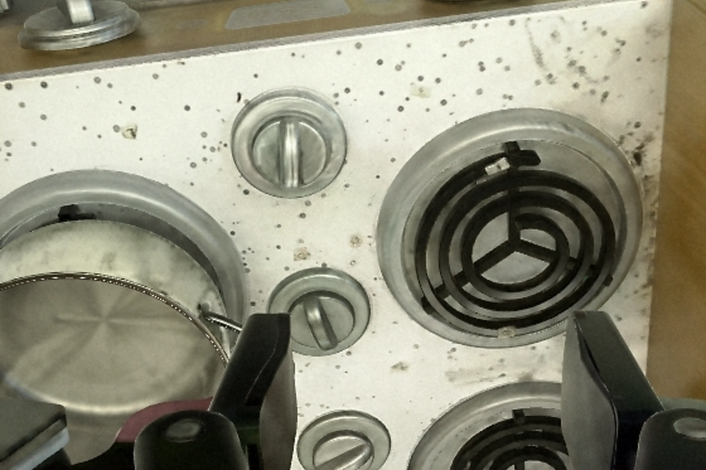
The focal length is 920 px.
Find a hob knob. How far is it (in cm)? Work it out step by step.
Location: (351, 449)
Edge pixels: (311, 455), (374, 455)
Size in pixels = 374 - 311 = 63 px
Actual size ≈ 3.5 cm
Distance from the camera = focal length · actual size / size in pixels = 920 · 3.5 / 63 = 51.1 cm
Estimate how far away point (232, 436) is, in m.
0.105
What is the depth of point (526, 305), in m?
0.471
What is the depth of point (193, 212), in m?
0.430
